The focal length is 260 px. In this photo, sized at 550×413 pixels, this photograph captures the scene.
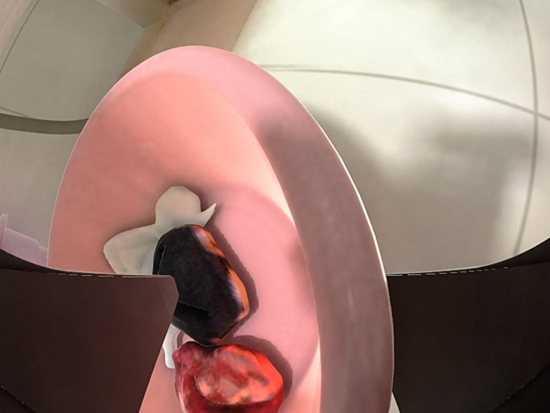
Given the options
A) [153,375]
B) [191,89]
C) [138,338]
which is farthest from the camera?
[153,375]

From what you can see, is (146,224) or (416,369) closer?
(416,369)

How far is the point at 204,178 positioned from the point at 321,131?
174 millimetres

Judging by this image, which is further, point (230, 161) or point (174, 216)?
point (174, 216)

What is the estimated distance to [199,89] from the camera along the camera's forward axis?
103mm

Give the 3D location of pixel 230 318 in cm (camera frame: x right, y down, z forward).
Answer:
(-3.1, 7.8, 16.8)

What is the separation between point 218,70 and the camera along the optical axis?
80 mm

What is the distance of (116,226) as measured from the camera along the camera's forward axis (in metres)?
0.233

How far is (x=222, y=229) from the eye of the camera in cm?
22.2

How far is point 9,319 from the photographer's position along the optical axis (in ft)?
0.068

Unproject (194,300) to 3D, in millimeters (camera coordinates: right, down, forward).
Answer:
(-55, 65, 165)

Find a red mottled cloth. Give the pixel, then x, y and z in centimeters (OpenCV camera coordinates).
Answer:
(227, 380), at (-2.9, 11.2, 13.9)

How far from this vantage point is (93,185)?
0.205 m

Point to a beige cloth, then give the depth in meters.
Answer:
[132, 255], 0.230 meters

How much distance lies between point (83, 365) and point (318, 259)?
0.055m

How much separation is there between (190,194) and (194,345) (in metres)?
0.132

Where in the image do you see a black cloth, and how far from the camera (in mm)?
(206, 272), 178 mm

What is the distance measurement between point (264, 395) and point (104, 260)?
0.688 feet

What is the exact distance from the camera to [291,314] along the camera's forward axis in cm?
17.5

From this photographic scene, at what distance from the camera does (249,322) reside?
19.2cm
